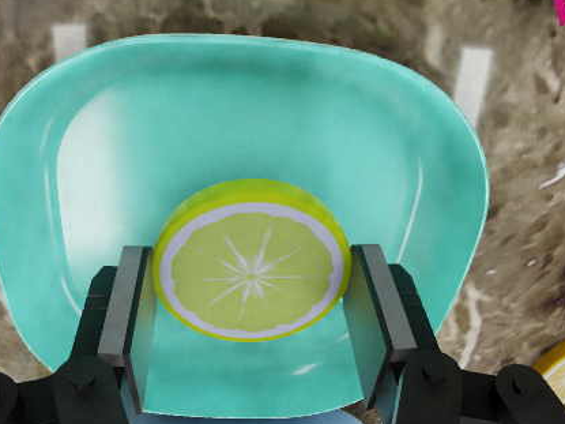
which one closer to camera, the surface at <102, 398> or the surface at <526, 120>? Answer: surface at <102, 398>
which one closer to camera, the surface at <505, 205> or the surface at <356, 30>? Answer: surface at <356, 30>
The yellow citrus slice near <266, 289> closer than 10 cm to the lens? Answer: No
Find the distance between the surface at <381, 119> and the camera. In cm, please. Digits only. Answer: 13.6
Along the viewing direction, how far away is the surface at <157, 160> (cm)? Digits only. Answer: 13.7
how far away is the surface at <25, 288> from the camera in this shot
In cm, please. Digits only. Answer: 14.4
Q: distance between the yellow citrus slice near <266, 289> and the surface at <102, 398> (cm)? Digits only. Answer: 5.8
